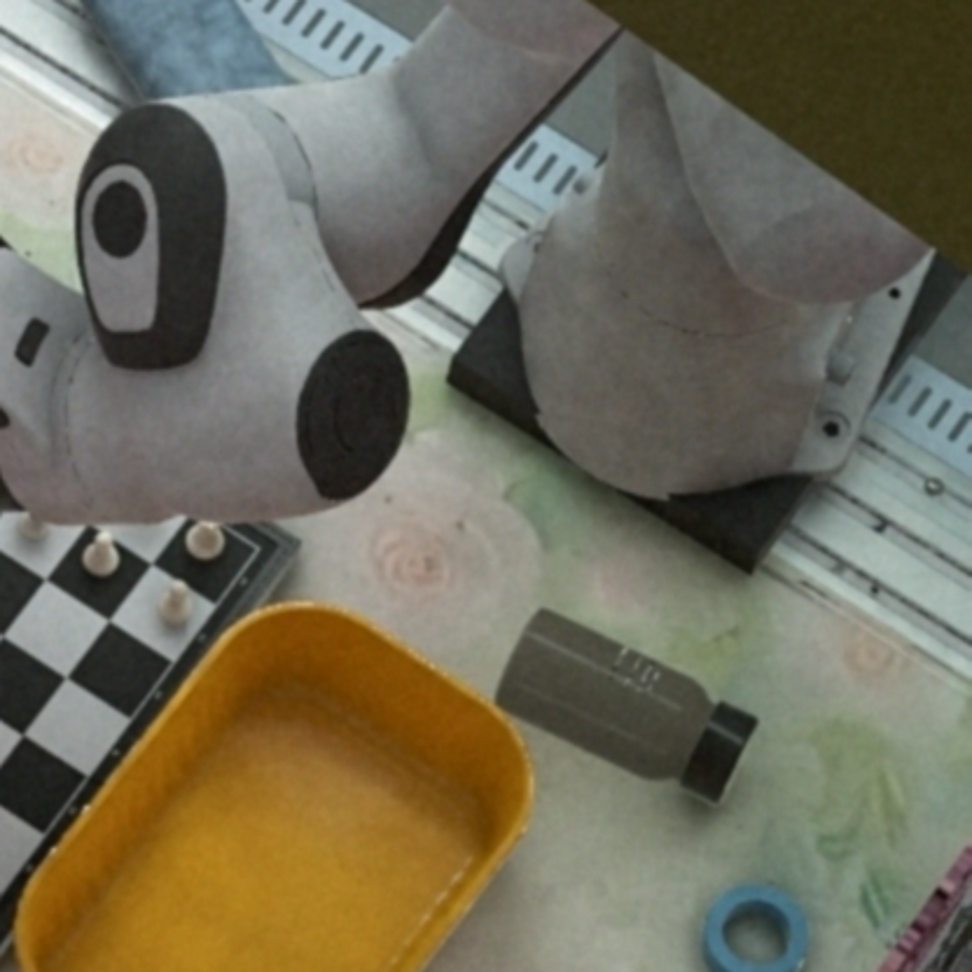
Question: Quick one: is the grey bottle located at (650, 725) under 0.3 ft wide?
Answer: Yes.

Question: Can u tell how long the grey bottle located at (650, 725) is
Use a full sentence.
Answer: Measured along its longest side, the grey bottle located at (650, 725) is about 0.3 ft.

